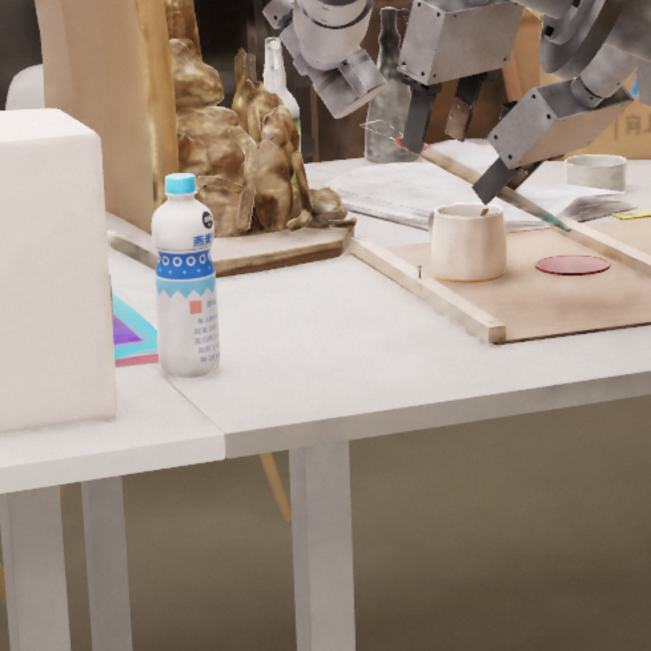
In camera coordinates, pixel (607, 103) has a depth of 224 cm.
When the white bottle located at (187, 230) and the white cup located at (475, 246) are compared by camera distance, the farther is the white cup.
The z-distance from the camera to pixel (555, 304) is 236 cm.
